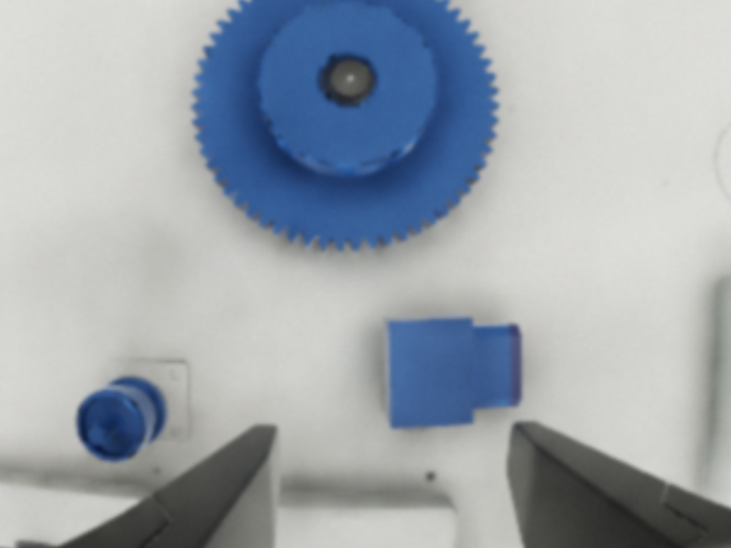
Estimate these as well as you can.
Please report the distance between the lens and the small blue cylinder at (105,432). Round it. It's roughly 4 inches from the lens.
